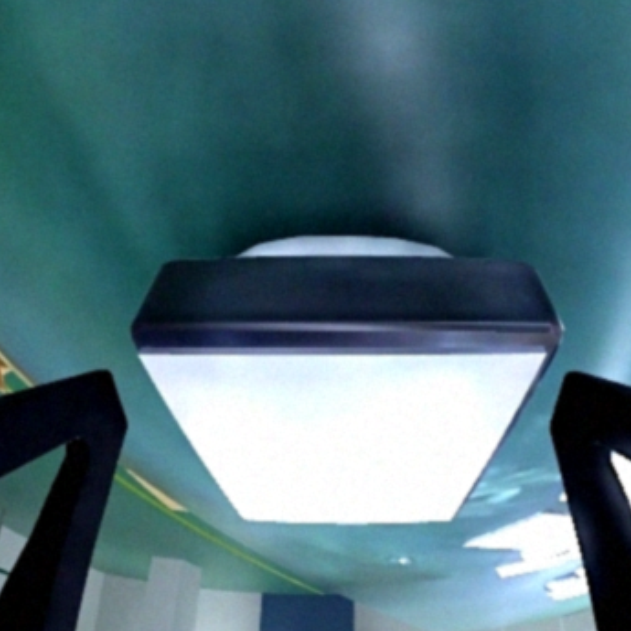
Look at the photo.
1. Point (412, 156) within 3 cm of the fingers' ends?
nope
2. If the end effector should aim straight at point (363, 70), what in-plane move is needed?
0.5 cm to the right; 5.9 cm up
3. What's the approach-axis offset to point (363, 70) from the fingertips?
1.6 cm
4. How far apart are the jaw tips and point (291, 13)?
7.0 cm
